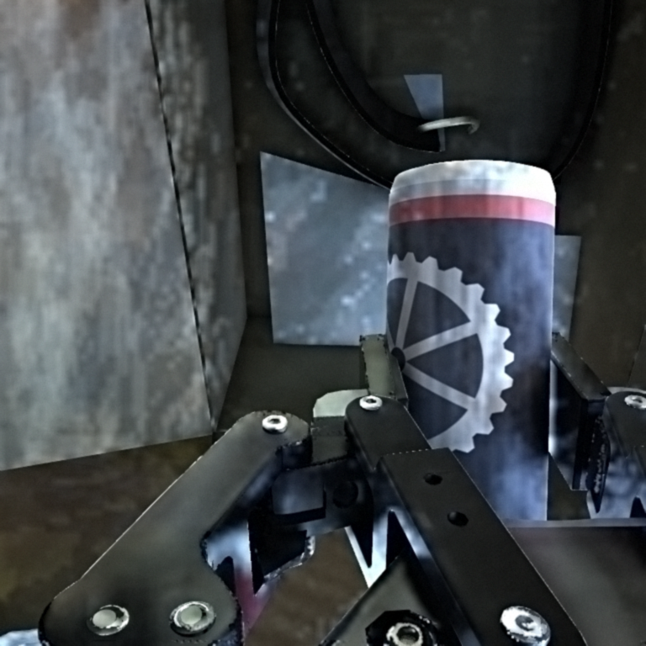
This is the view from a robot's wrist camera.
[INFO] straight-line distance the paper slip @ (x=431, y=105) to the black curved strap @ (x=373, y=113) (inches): 1.6
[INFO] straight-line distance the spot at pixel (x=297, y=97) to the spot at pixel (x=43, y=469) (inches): 15.9
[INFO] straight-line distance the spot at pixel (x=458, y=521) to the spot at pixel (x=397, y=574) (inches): 0.4
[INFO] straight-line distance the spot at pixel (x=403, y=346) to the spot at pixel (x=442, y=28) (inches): 11.2
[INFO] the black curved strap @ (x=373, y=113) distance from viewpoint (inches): 14.8
